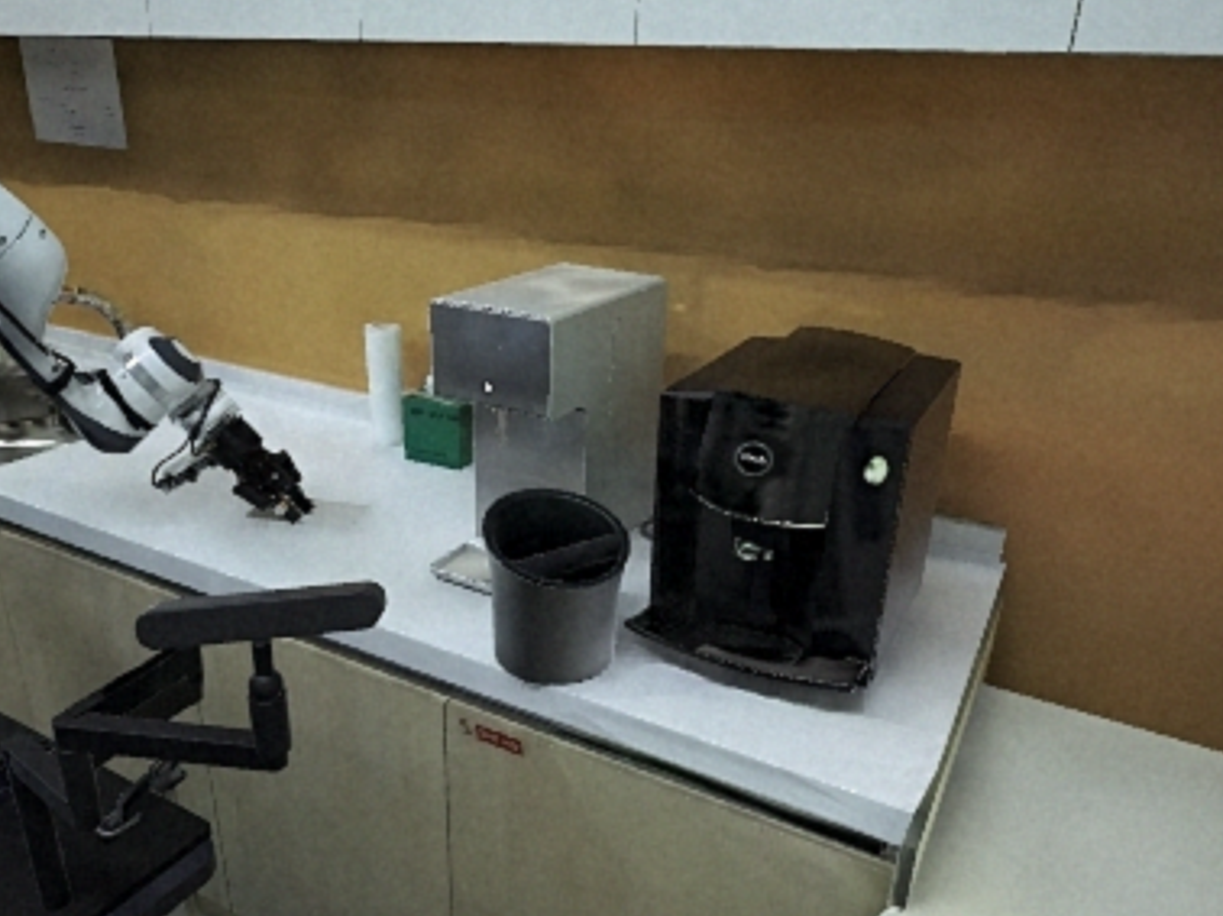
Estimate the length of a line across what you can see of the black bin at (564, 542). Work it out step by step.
Physical size: about 17.1 cm
Edges: (485, 538), (630, 538)
Apparent size = 630 - 485 = 145 px
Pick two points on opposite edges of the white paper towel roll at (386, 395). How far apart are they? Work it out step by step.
Physical size: about 22.3 cm
Edges: (381, 324), (390, 446)
Apparent size = sqrt((390 - 381)^2 + (446 - 324)^2) = 122 px
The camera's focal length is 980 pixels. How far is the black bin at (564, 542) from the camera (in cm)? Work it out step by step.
Depth = focal length * physical size / apparent size = 980 * 17.1 / 145 = 115.6 cm
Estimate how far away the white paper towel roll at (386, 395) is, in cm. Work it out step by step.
Depth = focal length * physical size / apparent size = 980 * 22.3 / 122 = 179.1 cm
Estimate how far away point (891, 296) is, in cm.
140.2
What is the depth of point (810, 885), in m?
1.06
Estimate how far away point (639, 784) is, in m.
1.14
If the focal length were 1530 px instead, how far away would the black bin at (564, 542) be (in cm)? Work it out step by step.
Depth = focal length * physical size / apparent size = 1530 * 17.1 / 145 = 180.4 cm
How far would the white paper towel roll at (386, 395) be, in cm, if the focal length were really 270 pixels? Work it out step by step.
Depth = focal length * physical size / apparent size = 270 * 22.3 / 122 = 49.4 cm
